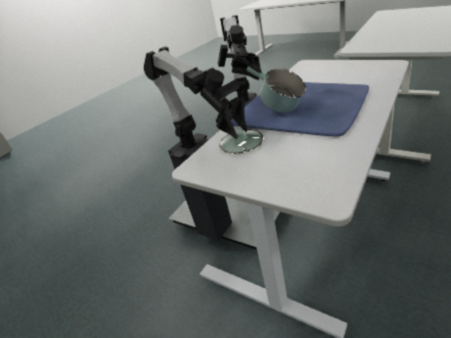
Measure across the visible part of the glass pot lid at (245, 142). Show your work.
Actual size ~ 16.9 cm
Edges: (219, 142), (263, 142)
Apparent size = 263 - 219 = 44 px
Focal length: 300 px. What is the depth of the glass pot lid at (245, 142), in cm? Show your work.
Depth = focal length * actual size / apparent size = 300 * 16.9 / 44 = 115.2 cm
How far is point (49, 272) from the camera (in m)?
1.732
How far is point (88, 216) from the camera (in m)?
2.108
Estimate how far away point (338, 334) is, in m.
1.175
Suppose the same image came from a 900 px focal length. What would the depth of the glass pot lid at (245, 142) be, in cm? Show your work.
Depth = focal length * actual size / apparent size = 900 * 16.9 / 44 = 345.7 cm
